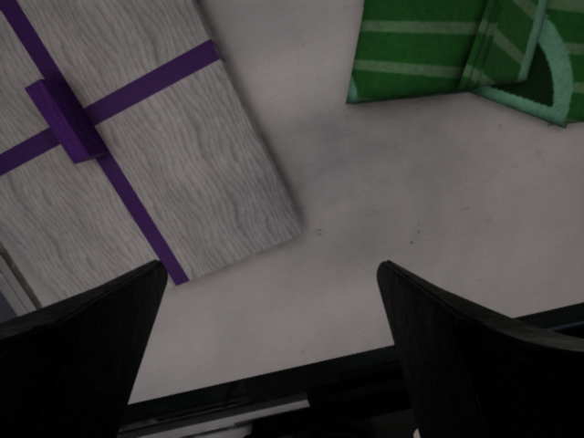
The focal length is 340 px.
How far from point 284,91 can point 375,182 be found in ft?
0.34

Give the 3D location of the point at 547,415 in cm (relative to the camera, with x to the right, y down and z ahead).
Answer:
(4.7, 3.6, 6.2)

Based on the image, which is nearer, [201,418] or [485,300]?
[485,300]

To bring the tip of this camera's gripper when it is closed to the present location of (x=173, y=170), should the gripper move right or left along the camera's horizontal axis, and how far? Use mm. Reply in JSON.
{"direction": "left", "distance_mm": 85}

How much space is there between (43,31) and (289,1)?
17.6 cm

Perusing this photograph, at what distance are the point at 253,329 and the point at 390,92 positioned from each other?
0.25m

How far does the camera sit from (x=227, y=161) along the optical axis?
0.26 metres

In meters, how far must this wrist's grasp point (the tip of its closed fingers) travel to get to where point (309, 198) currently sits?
0.16

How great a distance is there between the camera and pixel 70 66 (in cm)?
24.5

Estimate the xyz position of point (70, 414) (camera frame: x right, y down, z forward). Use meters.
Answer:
(-0.056, 0.049, 0.085)

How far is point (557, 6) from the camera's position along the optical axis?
23.4cm

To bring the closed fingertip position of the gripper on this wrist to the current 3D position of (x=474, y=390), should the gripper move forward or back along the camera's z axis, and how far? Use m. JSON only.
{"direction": "back", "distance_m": 0.060}

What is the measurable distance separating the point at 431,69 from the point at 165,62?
0.605 feet

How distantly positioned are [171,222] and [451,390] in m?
0.24

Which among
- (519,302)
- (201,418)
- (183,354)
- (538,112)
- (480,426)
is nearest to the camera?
(480,426)

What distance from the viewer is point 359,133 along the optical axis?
0.27m

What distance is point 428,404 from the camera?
10.4 cm

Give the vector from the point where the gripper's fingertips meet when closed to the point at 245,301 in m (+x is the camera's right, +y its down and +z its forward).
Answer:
(-0.037, 0.065, 0.188)

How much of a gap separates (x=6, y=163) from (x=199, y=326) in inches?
8.45

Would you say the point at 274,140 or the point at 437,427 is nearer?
the point at 437,427

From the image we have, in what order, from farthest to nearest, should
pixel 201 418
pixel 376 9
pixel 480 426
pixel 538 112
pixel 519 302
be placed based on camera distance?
pixel 201 418
pixel 519 302
pixel 538 112
pixel 376 9
pixel 480 426

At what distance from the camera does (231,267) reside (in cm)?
31.6

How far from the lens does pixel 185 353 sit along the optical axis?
13.79 inches

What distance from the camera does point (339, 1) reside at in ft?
0.80

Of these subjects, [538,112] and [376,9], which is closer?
[376,9]

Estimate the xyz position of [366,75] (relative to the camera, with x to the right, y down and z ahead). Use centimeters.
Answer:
(5.5, -10.6, 24.9)

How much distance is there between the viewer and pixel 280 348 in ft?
1.13
